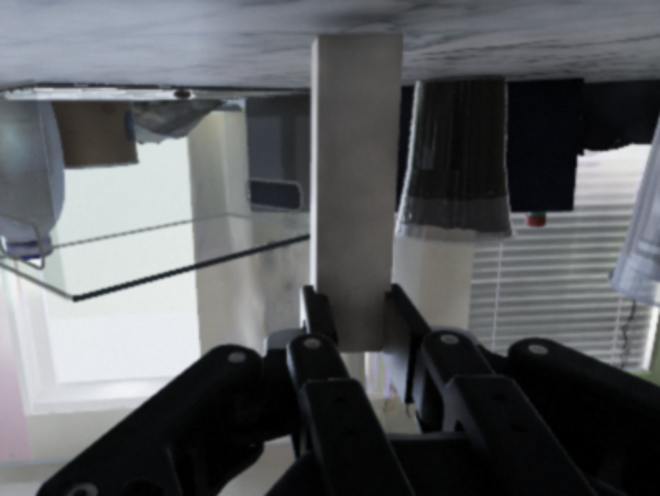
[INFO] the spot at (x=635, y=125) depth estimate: 56.8cm
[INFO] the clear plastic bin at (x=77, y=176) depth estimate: 28.0cm
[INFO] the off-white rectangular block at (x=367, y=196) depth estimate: 15.6cm
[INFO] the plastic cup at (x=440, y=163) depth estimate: 40.3cm
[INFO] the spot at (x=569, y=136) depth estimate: 49.6cm
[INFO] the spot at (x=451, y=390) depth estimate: 10.8cm
